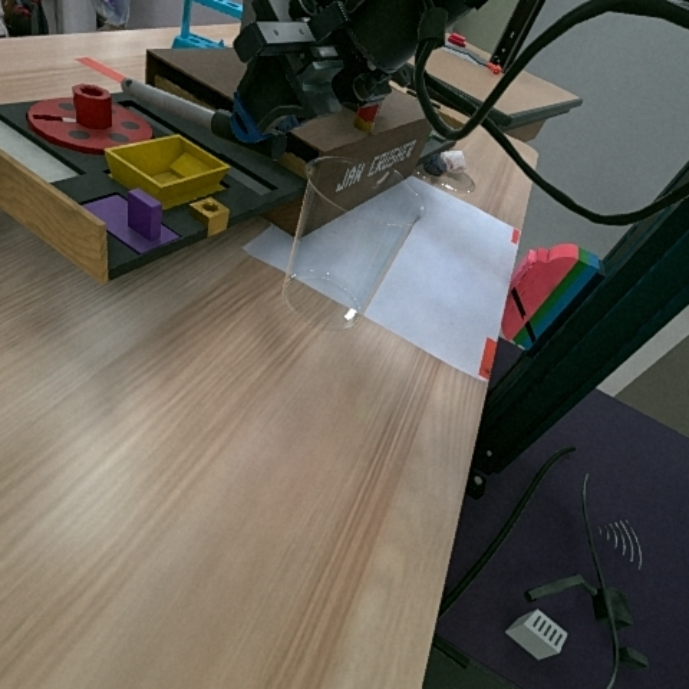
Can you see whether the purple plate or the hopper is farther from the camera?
The hopper.
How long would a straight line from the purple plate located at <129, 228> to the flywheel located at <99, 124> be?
110 millimeters.
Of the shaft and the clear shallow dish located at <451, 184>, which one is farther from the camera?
The clear shallow dish.
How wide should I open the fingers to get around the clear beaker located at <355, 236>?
63 millimeters.
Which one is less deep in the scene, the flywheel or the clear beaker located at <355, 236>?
The clear beaker.
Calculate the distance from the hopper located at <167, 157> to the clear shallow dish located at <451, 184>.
385 millimeters.
